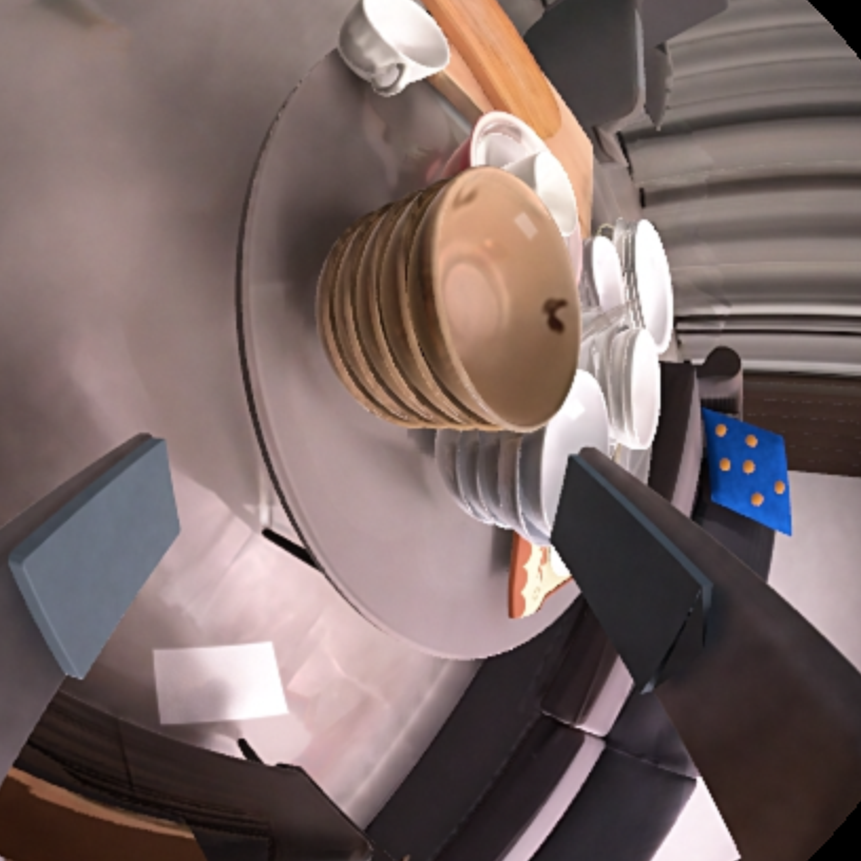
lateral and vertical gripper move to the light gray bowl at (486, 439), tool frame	2.8 in right and 1.9 in down.
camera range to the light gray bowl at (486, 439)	9.9 in.
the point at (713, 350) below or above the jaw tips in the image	Above.
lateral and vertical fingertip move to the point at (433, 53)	2.1 in right and 10.2 in up.
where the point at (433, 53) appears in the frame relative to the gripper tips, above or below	Above.
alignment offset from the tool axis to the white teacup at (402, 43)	1.0 in right and 10.9 in up.
